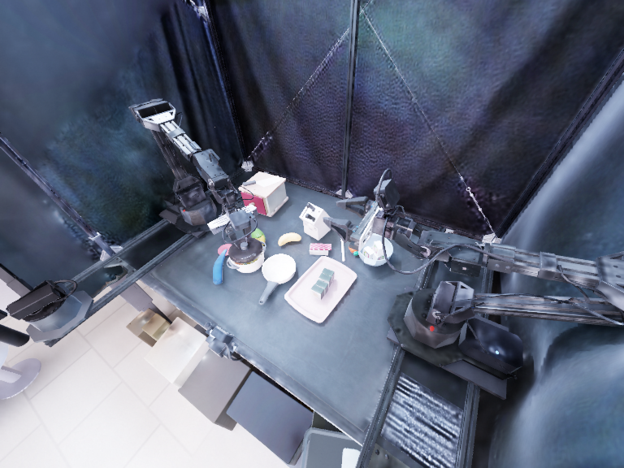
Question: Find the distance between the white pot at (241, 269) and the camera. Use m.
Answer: It's roughly 0.807m from the lens.

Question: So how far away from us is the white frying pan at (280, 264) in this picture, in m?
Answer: I'd estimate 0.848m.

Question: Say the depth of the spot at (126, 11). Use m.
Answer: Looks like 0.715m.

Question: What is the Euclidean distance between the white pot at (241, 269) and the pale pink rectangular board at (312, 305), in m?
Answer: The distance is about 0.269m.

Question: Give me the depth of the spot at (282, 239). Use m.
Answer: That's 0.898m.

